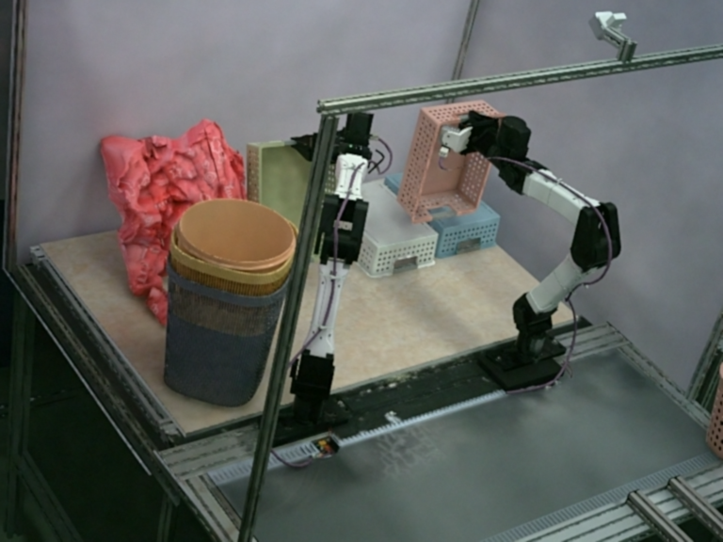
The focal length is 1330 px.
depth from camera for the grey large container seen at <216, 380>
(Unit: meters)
2.71 m.
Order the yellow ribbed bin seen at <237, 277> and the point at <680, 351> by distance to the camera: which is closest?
The yellow ribbed bin seen at <237, 277>.
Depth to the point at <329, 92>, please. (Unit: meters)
3.39 m.
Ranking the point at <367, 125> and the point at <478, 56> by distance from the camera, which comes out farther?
The point at <478, 56>.
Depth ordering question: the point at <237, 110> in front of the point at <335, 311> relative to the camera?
No.
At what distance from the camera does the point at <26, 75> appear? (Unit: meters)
2.87 m.
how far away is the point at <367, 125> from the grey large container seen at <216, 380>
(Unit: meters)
0.65 m.
